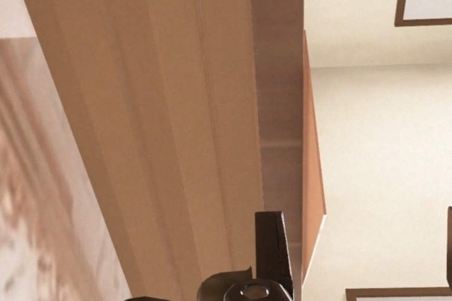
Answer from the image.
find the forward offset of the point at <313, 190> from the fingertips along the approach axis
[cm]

6

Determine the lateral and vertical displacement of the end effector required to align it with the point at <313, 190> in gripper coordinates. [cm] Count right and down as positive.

(-1, 1)

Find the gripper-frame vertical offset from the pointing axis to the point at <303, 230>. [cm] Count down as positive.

7

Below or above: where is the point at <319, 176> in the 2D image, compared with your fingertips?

above

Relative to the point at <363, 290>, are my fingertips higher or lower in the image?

higher

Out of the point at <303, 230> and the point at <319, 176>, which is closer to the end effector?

point at <319, 176>

